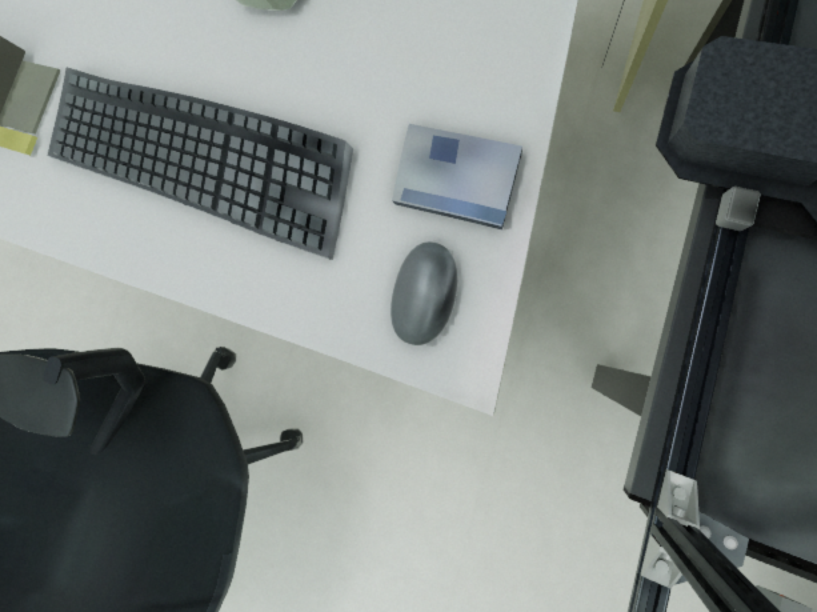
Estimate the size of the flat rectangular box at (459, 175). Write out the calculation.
Actual size: about 11.0 cm
Edges: (399, 161), (512, 188)
Size in pixels = sqrt((512 - 399)^2 + (188 - 161)^2) = 116 px
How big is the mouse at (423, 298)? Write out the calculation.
Actual size: about 9.6 cm
Edges: (412, 345), (437, 242)
Size in pixels = sqrt((437 - 412)^2 + (345 - 242)^2) = 106 px
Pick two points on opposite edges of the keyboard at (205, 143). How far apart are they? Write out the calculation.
Actual size: about 11.5 cm
Edges: (185, 205), (219, 104)
Size in pixels = sqrt((219 - 185)^2 + (205 - 104)^2) = 107 px
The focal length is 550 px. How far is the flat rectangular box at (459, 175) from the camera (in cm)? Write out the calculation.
Distance from the camera = focal length * actual size / size in pixels = 550 * 11.0 / 116 = 52.2 cm
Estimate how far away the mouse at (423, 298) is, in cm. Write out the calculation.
Distance from the camera = focal length * actual size / size in pixels = 550 * 9.6 / 106 = 49.8 cm
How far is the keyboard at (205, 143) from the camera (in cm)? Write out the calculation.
Distance from the camera = focal length * actual size / size in pixels = 550 * 11.5 / 107 = 59.1 cm
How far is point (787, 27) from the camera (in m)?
0.450
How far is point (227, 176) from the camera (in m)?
0.570
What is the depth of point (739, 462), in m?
0.419
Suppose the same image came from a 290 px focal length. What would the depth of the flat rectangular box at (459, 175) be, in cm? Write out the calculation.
Distance from the camera = focal length * actual size / size in pixels = 290 * 11.0 / 116 = 27.5 cm
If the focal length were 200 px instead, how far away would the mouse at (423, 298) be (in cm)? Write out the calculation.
Distance from the camera = focal length * actual size / size in pixels = 200 * 9.6 / 106 = 18.1 cm
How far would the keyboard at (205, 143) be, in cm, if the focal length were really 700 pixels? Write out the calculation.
Distance from the camera = focal length * actual size / size in pixels = 700 * 11.5 / 107 = 75.2 cm
